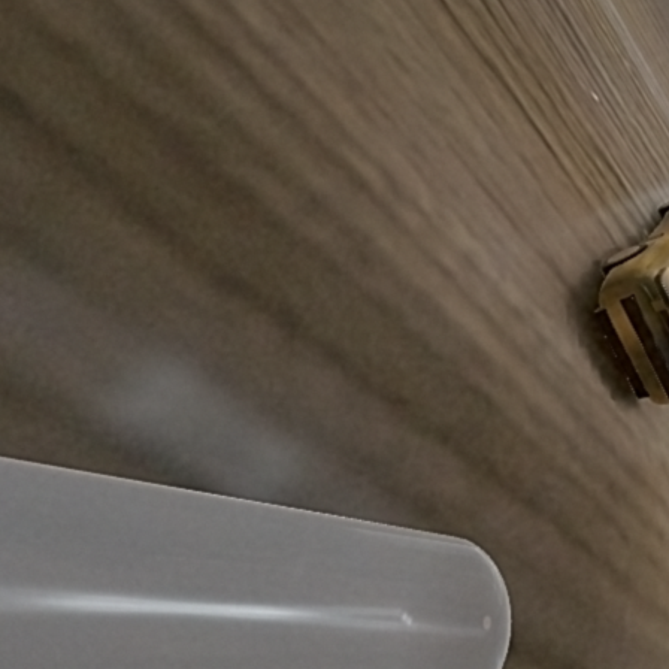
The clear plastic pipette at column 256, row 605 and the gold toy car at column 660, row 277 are 59 mm apart.
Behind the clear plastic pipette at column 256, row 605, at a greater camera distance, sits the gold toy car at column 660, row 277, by 24 mm.
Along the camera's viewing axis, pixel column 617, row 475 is 62 mm out.
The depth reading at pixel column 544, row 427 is 57 mm.
